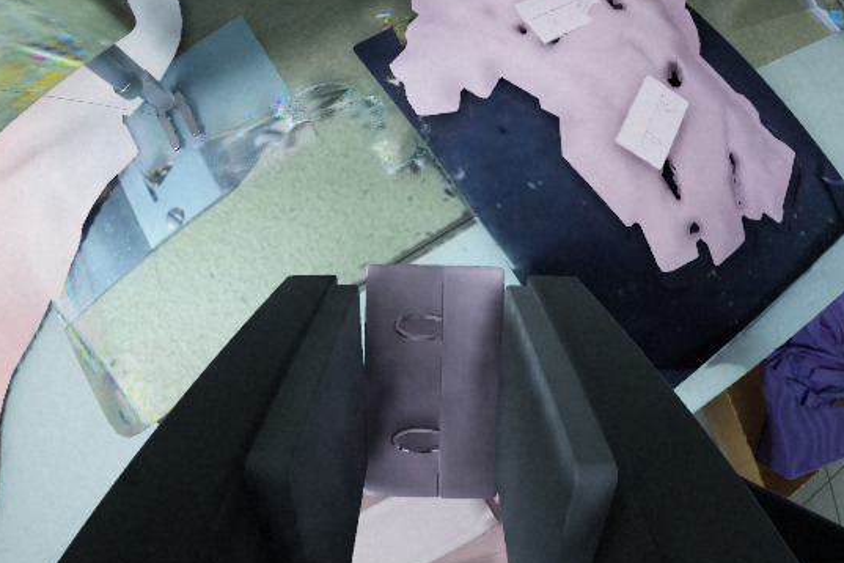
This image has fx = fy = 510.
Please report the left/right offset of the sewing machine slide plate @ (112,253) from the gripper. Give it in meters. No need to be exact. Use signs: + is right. -0.13
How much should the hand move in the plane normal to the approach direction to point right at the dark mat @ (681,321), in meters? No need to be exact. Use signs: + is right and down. 0.10, 0.04
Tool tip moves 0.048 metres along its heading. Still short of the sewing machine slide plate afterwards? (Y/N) Y
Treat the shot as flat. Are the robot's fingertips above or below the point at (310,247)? below
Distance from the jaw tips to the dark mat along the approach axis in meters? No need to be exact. 0.11
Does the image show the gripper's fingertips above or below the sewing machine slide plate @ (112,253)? below
